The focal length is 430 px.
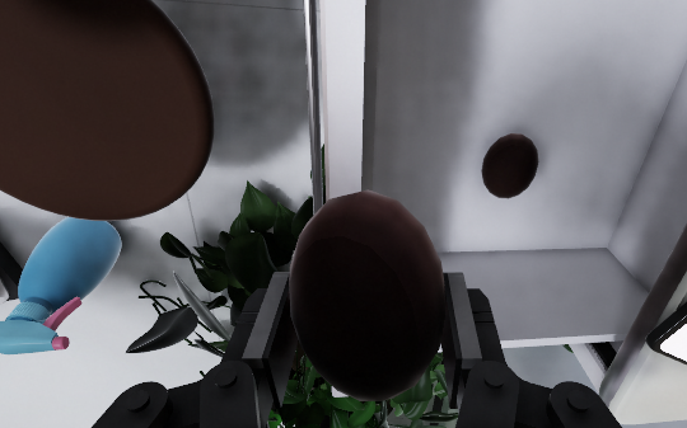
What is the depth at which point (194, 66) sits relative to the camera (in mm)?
377

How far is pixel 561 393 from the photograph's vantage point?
92 mm

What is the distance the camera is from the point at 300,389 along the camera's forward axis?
543mm

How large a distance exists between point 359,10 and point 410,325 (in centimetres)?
13.2

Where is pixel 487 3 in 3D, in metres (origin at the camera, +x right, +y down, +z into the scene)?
(0.110, -0.157, 0.328)

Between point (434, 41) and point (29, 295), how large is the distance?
51.2 cm

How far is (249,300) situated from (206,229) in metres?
0.550

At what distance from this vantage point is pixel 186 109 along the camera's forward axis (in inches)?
15.29

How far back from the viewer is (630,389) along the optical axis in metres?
0.283

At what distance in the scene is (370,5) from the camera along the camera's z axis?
21.2 centimetres

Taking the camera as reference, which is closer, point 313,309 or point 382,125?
point 313,309

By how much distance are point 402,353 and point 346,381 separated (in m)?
0.020

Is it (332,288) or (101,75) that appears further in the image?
(101,75)

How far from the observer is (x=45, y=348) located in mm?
479

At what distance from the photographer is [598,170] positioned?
401mm

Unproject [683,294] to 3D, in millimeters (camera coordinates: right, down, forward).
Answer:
(208, 48, 238)

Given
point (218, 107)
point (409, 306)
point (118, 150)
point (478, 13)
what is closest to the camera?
point (409, 306)
